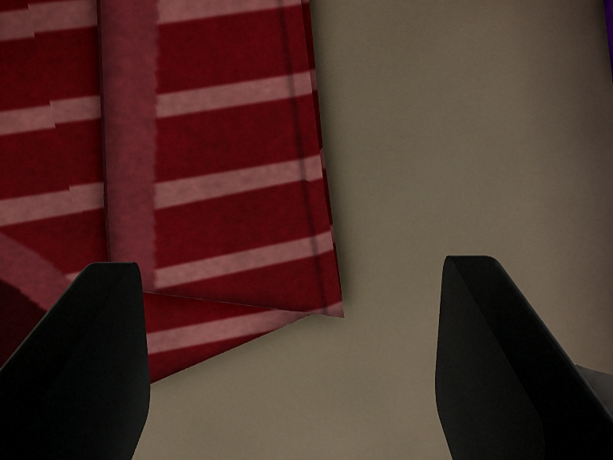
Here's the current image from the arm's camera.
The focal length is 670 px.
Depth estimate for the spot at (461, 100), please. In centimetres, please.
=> About 21.8 cm.
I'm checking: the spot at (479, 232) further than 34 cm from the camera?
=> No.
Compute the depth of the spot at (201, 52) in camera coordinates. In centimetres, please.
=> Close to 19.2 cm.
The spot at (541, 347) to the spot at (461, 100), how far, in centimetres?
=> Close to 17.0 cm.
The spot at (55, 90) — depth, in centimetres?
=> Roughly 19.3 cm.
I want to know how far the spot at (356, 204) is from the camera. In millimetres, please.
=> Its depth is about 224 mm.
